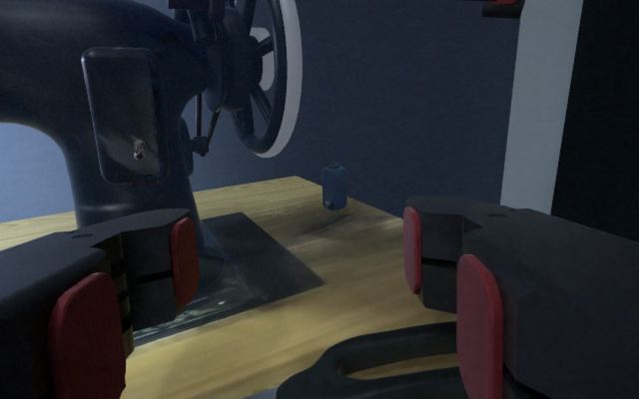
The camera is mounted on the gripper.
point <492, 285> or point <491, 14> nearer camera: point <492, 285>
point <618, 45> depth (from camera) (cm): 54.9
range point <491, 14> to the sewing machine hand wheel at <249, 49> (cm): 32.1
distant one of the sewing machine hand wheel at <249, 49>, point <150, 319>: sewing machine hand wheel at <249, 49>
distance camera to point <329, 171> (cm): 36.5
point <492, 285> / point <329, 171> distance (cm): 29.8
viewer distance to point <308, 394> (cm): 13.3
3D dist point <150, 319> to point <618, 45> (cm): 71.8
